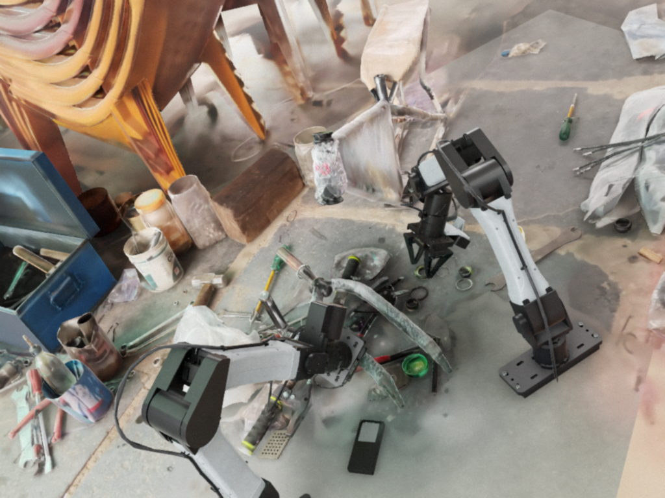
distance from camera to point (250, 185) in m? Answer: roughly 1.81m
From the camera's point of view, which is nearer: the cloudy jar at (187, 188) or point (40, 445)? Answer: point (40, 445)
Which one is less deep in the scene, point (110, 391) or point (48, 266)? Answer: point (110, 391)
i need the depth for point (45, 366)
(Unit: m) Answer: roughly 1.43m
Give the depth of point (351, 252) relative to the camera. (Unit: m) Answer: roughly 1.64m
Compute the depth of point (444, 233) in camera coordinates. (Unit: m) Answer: roughly 1.48m
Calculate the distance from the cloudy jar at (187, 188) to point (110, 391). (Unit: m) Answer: roughly 0.60m
